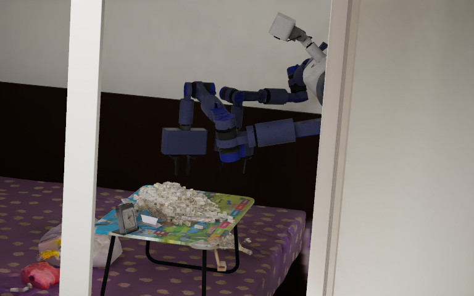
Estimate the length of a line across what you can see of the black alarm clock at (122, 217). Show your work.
True size ≈ 9.3 cm
Opposite edges: (119, 205), (126, 234)
Size in the image = √((126 − 119)² + (234 − 205)²) = 30 px
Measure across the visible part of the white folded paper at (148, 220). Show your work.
True size ≈ 6.4 cm
Opposite edges: (142, 218), (160, 224)
Size in the image = √((160 − 142)² + (224 − 218)²) = 19 px
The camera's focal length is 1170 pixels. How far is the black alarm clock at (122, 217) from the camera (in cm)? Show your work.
Depth = focal length × true size / size in the image = 1170 × 9.3 / 30 = 362.7 cm
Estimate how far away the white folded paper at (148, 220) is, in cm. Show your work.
Depth = focal length × true size / size in the image = 1170 × 6.4 / 19 = 394.1 cm
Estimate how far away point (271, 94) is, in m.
4.60
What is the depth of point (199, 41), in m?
5.07
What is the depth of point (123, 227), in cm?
361.4
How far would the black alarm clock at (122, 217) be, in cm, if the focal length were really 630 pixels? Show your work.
Depth = focal length × true size / size in the image = 630 × 9.3 / 30 = 195.3 cm
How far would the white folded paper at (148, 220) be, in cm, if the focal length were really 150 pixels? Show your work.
Depth = focal length × true size / size in the image = 150 × 6.4 / 19 = 50.5 cm
